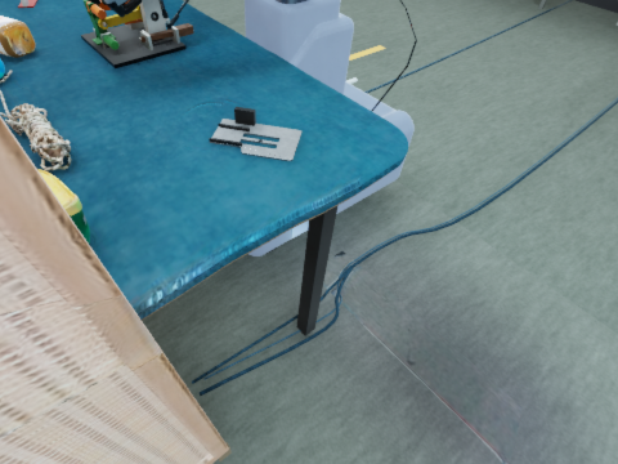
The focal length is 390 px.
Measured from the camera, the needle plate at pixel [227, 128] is sixty-four centimetres away.
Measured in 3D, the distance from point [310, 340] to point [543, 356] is sixty-nine centimetres.
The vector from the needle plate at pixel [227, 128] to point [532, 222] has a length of one hundred thirty-eight centimetres.
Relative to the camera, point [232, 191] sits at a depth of fifty-five centimetres.
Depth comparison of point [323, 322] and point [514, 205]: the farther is point [514, 205].
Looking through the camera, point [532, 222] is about one hundred fifty-nine centimetres away.
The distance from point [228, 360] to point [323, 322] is thirty-one centimetres.
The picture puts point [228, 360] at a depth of one hundred nine centimetres.
